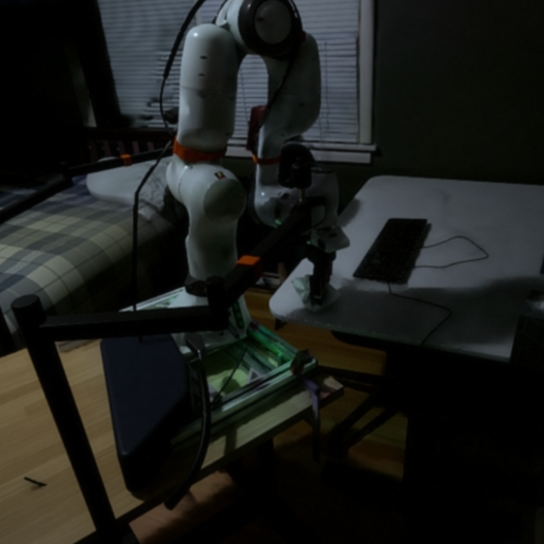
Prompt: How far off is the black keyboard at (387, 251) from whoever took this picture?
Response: 1.58 m

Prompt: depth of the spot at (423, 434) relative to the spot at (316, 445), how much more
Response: 0.37 m

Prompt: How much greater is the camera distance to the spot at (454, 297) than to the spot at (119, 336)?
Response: 0.75 m

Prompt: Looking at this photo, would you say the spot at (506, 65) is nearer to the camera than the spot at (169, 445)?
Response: Nope

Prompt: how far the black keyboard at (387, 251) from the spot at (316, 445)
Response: 0.71 m

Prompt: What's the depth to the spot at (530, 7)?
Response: 1.85 m

